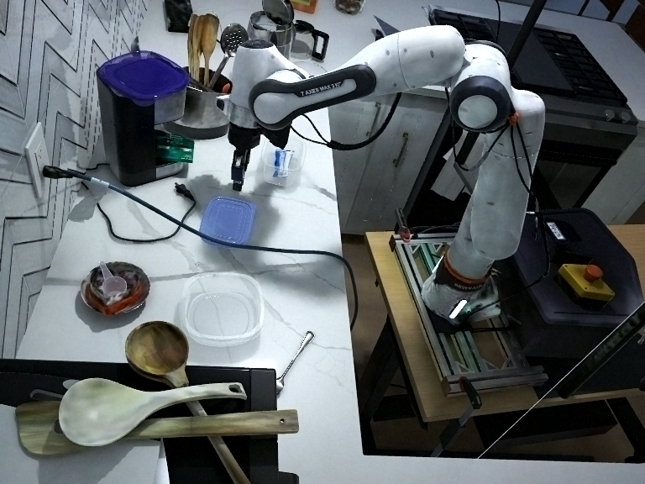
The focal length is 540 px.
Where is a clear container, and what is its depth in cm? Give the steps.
Pixel: (209, 318)
Endpoints: (179, 309), (265, 309)
Size in pixels = 265 - 179 = 86 px
True size ≈ 17.0 cm
Distance = focal length · true size / size in pixels = 540 · 17.0 / 86 = 106.7 cm
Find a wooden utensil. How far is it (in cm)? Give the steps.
Pixel: (166, 348)
Endpoints: (125, 355), (187, 355)
Size in pixels = 187 - 125 = 62 px
True size ≈ 7.2 cm
Distance = focal length · true size / size in pixels = 540 · 7.2 / 62 = 62.7 cm
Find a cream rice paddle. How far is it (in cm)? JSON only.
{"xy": [93, 412], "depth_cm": 58.3}
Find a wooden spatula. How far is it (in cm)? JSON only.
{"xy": [245, 423], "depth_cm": 61.5}
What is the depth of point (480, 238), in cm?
116.4
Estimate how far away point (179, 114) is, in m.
1.260
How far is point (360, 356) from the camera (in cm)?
221.7
